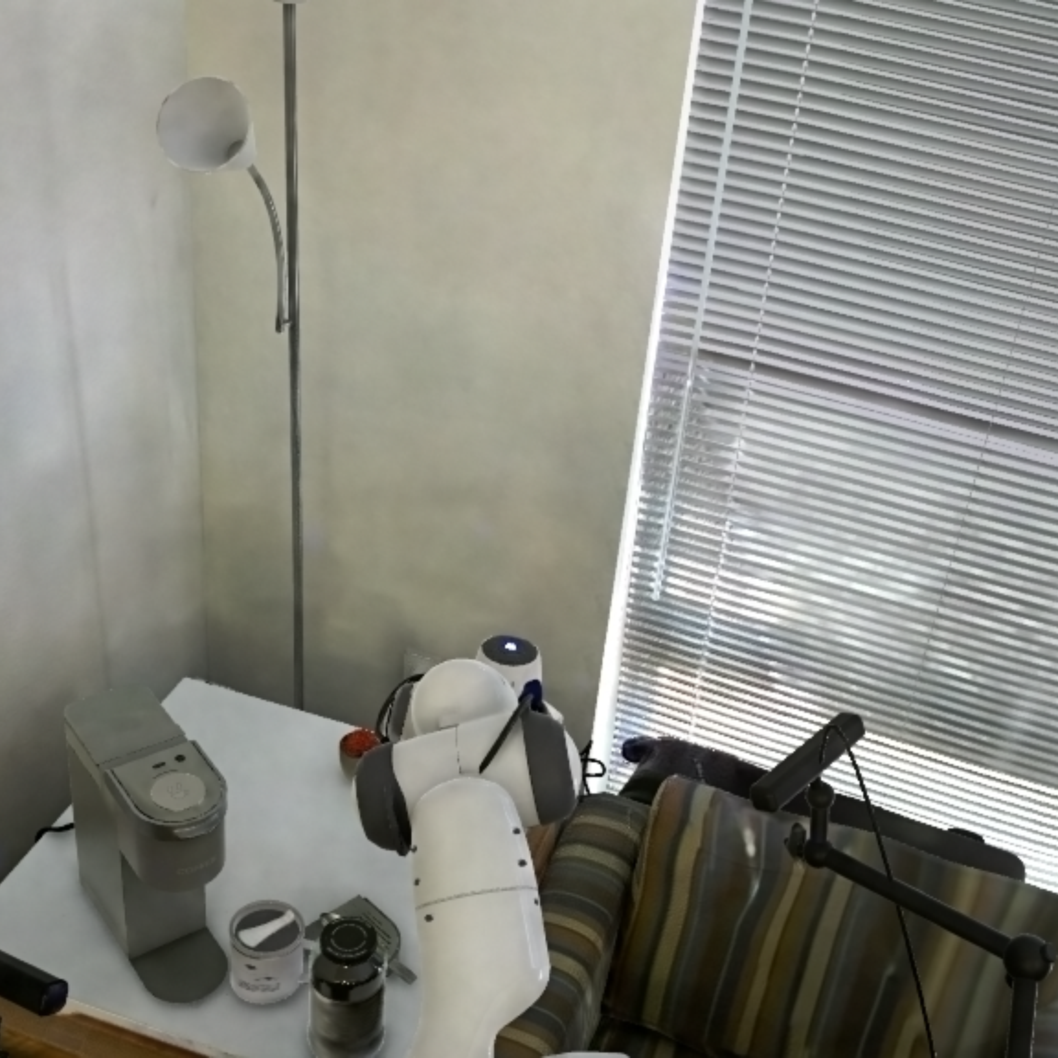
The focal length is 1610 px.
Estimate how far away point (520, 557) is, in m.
2.69
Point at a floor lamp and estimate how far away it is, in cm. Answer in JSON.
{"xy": [206, 135], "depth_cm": 196.5}
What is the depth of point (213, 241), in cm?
256.1
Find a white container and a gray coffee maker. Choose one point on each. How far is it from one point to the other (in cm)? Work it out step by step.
White container: pixel (263, 985), depth ≈ 197.1 cm
Gray coffee maker: pixel (147, 873), depth ≈ 187.3 cm
Offset in the image plane ≈ 19.5 cm
Depth offset = 197.1 − 187.3 = 9.8 cm
Distance = √(offset in the image plane² + depth offset²) = √(19.5² + 9.8²) = 21.8 cm
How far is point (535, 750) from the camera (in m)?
1.50
